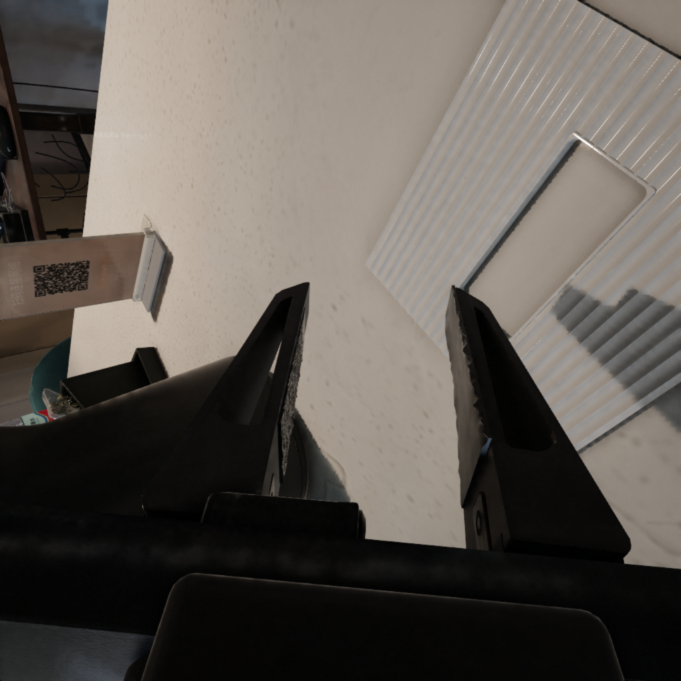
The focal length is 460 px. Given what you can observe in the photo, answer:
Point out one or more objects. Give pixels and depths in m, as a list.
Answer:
- black tray (147, 358): 0.491 m
- pink sign (56, 280): 0.407 m

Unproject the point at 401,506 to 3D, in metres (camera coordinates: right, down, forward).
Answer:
(0.034, 0.093, 0.257)

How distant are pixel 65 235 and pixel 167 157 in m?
1.090

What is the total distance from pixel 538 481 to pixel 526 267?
0.389 feet

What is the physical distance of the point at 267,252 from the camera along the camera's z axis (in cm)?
29.5

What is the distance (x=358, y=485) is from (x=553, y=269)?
0.178 meters

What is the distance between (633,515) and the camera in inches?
6.42

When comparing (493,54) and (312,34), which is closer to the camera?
(493,54)

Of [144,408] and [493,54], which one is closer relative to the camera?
[493,54]

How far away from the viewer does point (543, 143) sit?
0.496 feet

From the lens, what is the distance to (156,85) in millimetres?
353

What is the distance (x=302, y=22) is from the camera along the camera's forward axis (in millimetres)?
225

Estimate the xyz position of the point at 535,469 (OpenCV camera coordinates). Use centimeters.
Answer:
(3.1, 2.0, 7.2)

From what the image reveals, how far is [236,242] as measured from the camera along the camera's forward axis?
0.321m

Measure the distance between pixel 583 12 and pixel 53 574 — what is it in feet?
0.592

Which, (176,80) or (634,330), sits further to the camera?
(176,80)

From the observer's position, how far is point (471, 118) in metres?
0.168

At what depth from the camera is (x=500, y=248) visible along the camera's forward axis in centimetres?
17.6
